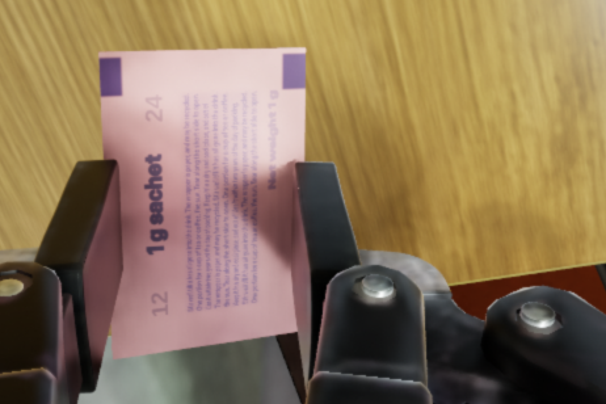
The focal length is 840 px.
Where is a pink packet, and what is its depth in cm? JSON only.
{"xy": [177, 185], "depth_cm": 14.5}
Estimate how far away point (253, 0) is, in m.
0.279
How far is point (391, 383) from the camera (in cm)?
8.1
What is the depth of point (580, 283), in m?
1.300
